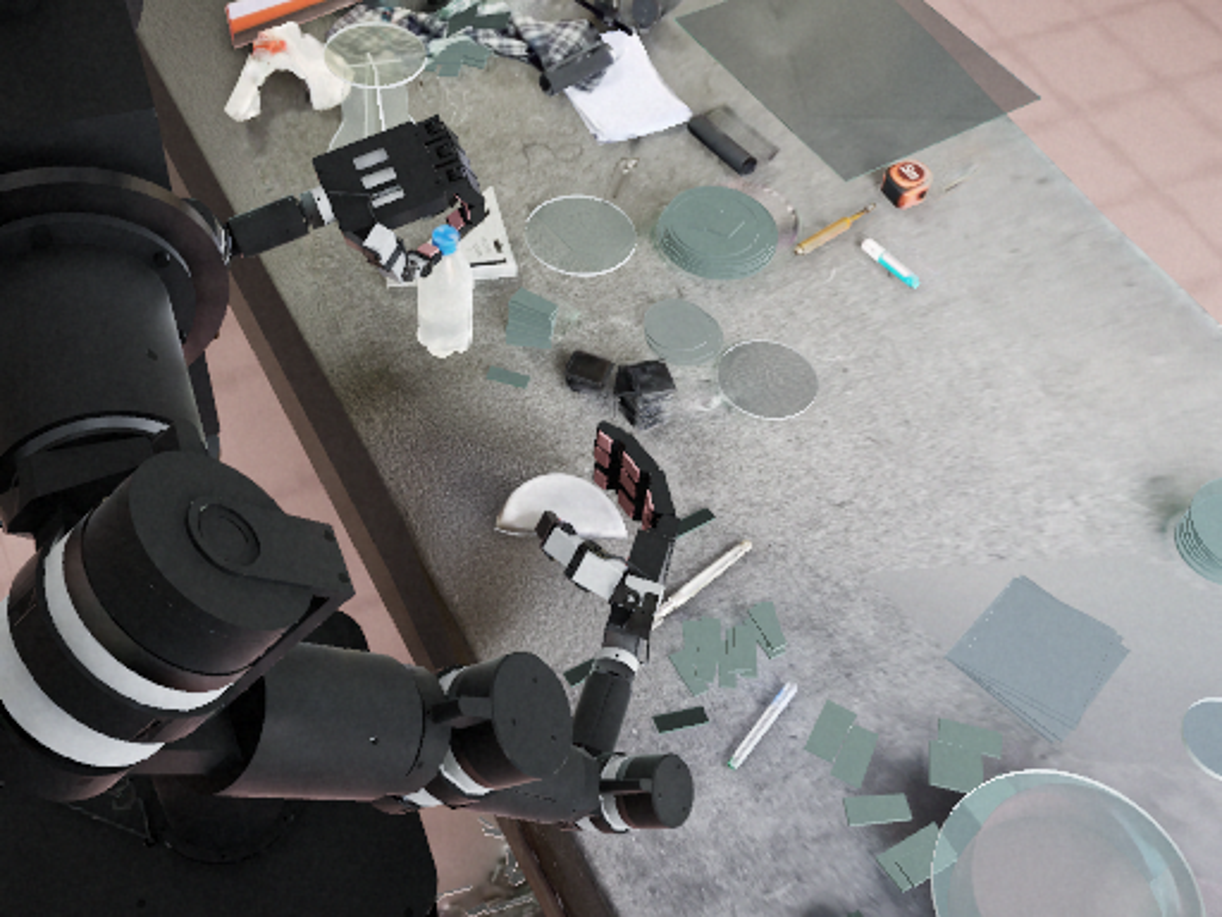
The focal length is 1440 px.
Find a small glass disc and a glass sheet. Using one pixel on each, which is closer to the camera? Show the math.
Small glass disc: pixel (681, 316), depth: about 210.4 cm
Glass sheet: pixel (1058, 634), depth: about 182.3 cm
Compare the depths: 182.3 < 210.4
Closer to the camera: glass sheet
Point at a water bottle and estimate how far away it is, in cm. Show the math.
Pixel: (442, 330)
Edges: (418, 303), (471, 303)
Apparent span = 471 - 418 = 53 px
Physical span: about 7.0 cm
Distance = focal length * physical span / apparent span = 1440 * 7.0 / 53 = 190.2 cm
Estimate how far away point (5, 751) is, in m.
0.80
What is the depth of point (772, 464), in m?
1.97
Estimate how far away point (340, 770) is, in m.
0.98
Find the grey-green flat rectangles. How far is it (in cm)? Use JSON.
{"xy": [855, 758], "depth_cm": 171.0}
